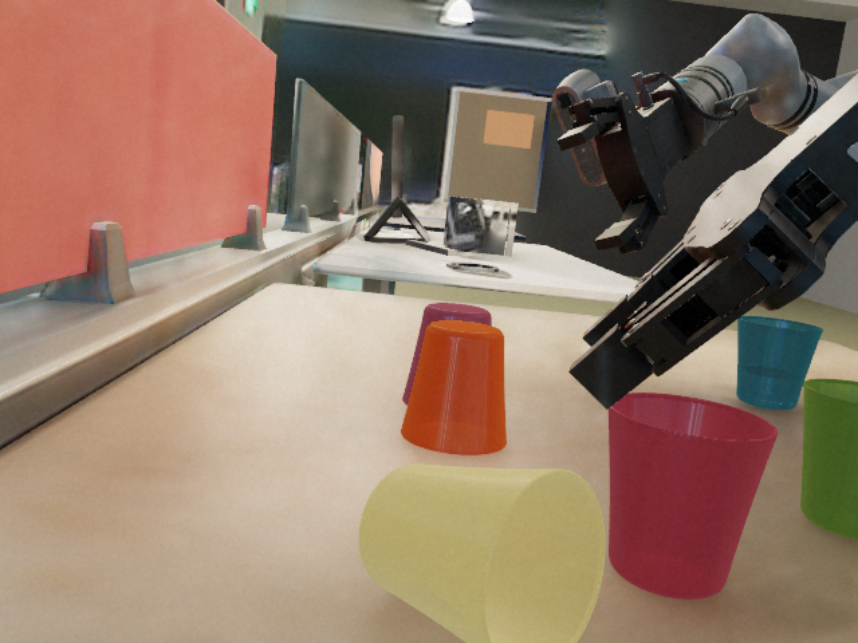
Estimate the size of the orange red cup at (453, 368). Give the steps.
Real size ≈ 9.5 cm
Edge pixels: (453, 320), (453, 454)
Apparent size = 454 - 320 = 134 px
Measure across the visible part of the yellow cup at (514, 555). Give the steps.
Real size ≈ 10.0 cm
Edge pixels: (359, 550), (604, 559)
Apparent size = √((604 - 359)² + (559 - 550)²) = 245 px
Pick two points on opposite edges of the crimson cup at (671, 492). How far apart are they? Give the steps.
Real size ≈ 6.2 cm
Edge pixels: (610, 472), (746, 517)
Apparent size = √((746 - 610)² + (517 - 472)²) = 143 px
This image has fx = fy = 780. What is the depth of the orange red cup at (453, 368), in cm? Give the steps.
Distance from the camera = focal length · real size / apparent size = 780 · 9.5 / 134 = 55.3 cm
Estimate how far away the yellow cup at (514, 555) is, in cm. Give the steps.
Distance from the camera = focal length · real size / apparent size = 780 · 10.0 / 245 = 31.8 cm
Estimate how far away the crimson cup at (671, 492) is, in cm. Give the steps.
Distance from the camera = focal length · real size / apparent size = 780 · 6.2 / 143 = 33.8 cm
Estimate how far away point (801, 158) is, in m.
0.215
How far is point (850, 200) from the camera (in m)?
0.214
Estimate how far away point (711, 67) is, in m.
0.631
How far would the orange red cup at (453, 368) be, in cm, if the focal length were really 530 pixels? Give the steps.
Distance from the camera = focal length · real size / apparent size = 530 · 9.5 / 134 = 37.6 cm
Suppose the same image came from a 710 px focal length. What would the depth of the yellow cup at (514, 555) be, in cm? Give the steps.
Distance from the camera = focal length · real size / apparent size = 710 · 10.0 / 245 = 29.0 cm
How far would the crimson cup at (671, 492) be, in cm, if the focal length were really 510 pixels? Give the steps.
Distance from the camera = focal length · real size / apparent size = 510 · 6.2 / 143 = 22.1 cm
